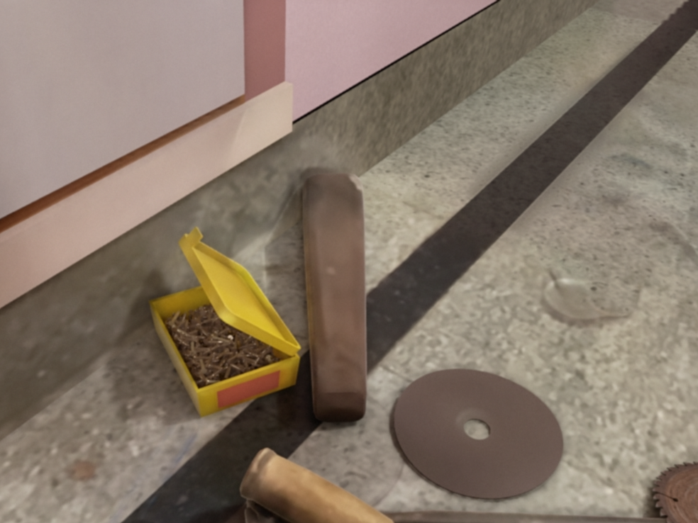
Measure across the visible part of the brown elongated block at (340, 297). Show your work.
Actual span ≈ 4.7 cm
Edges: (307, 298), (365, 297)
Span in the image = √((365 − 307)² + (298 − 297)²) = 58 px
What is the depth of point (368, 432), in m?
0.555
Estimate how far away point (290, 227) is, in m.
0.742
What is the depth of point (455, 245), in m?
0.733
